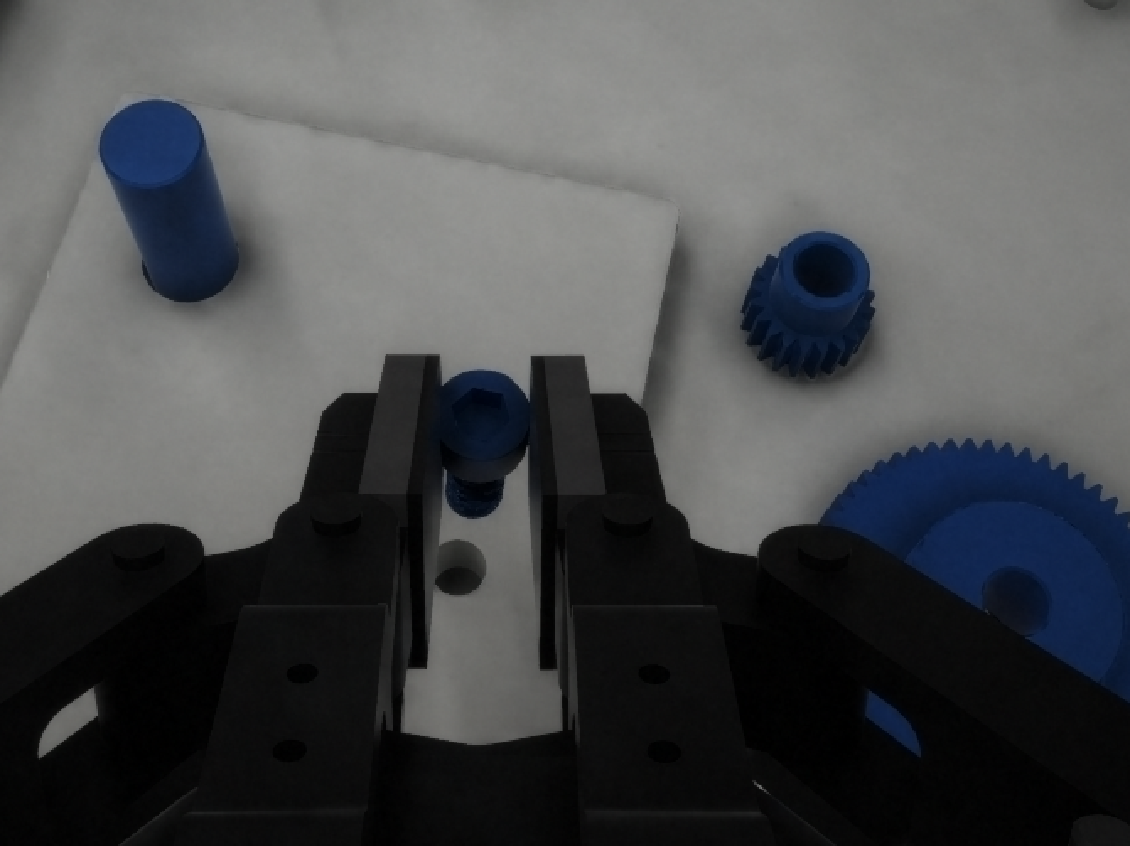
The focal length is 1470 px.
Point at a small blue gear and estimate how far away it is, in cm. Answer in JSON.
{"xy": [815, 305], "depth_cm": 24.7}
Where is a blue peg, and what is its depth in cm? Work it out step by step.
Pixel: (184, 236)
Edges: (124, 216), (218, 185)
Size in the image = sqrt((218 - 124)^2 + (216 - 185)^2) = 99 px
Physical size ≈ 1.6 cm
Distance = focal length * physical size / size in the image = 1470 * 1.6 / 99 = 23.8 cm
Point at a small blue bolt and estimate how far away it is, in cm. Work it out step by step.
Pixel: (501, 425)
Edges: (440, 444), (527, 444)
Size in the image = 527 - 440 = 87 px
Physical size ≈ 1.1 cm
Distance = focal length * physical size / size in the image = 1470 * 1.1 / 87 = 18.6 cm
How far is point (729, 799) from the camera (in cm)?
10.2
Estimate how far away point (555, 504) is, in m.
0.151
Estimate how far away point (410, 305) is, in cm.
25.4
